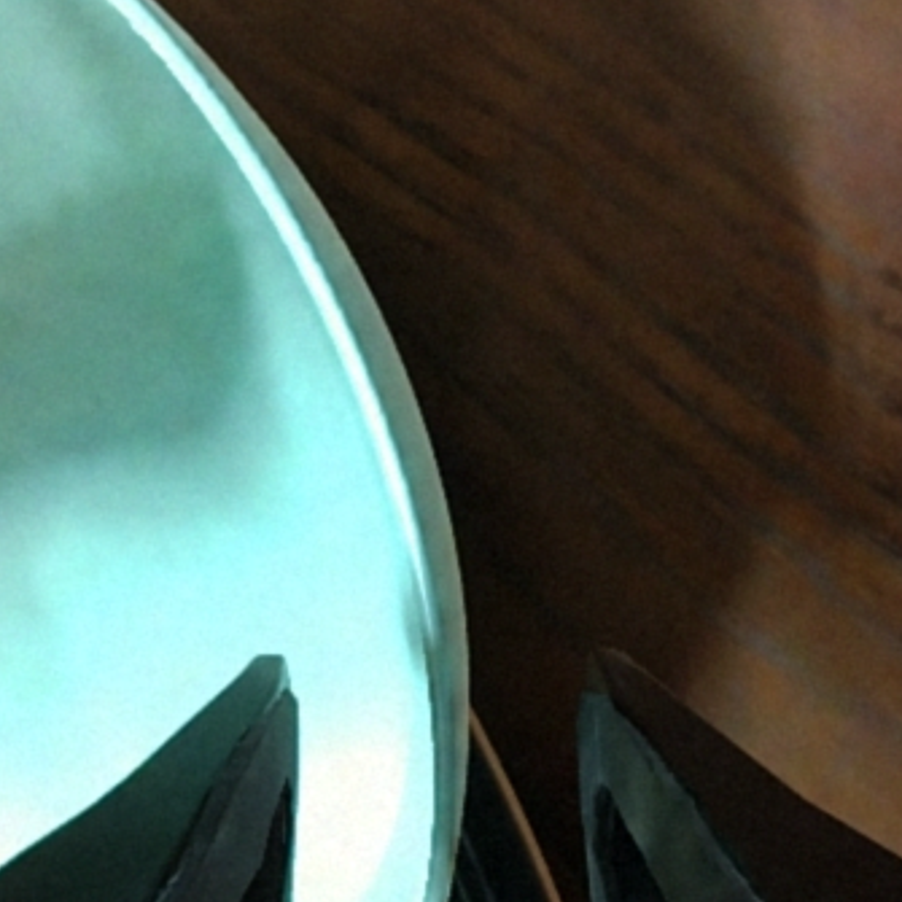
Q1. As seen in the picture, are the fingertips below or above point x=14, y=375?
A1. below

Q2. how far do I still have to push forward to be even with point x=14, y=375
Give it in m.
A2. 0.047 metres

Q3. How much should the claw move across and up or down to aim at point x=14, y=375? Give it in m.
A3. left 0.057 metres and up 0.017 metres

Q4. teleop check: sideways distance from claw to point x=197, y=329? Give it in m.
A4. left 0.028 metres

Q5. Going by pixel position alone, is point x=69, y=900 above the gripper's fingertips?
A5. no

